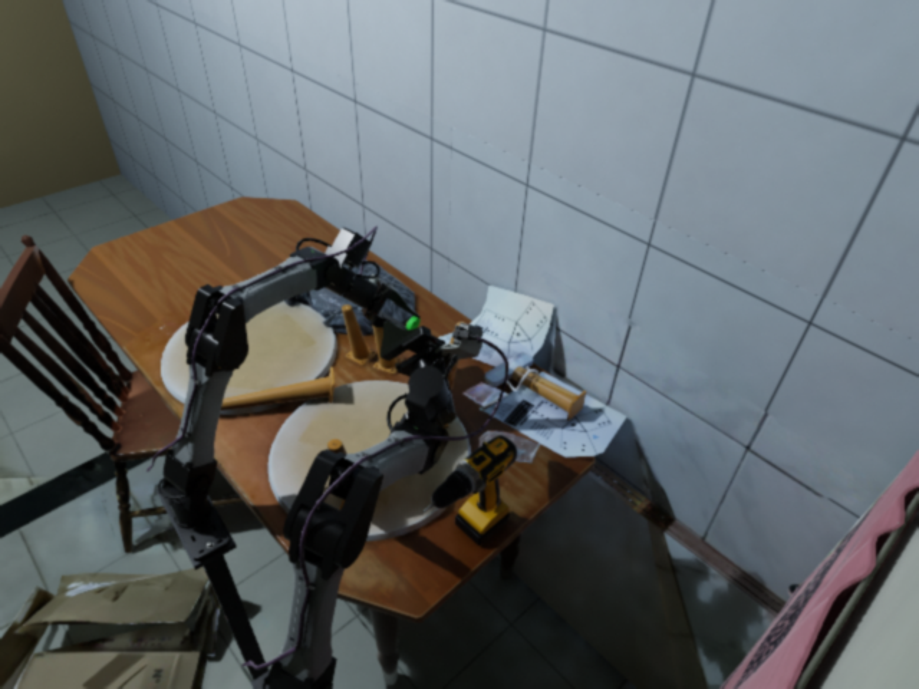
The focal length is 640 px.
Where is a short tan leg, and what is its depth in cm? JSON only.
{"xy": [544, 391], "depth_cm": 151.6}
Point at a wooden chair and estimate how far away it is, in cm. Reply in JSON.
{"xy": [148, 419], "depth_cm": 189.5}
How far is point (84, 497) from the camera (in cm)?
217.9
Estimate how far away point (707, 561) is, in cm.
146.2
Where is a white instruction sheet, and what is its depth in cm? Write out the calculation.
Pixel: (565, 434)
Endpoints: (512, 391), (608, 443)
Apparent span = sqrt((608 - 512)^2 + (443 - 391)^2) = 109 px
Real span: about 26.0 cm
Depth = focal length * real span / apparent span = 640 * 26.0 / 109 = 152.7 cm
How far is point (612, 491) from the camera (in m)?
1.601
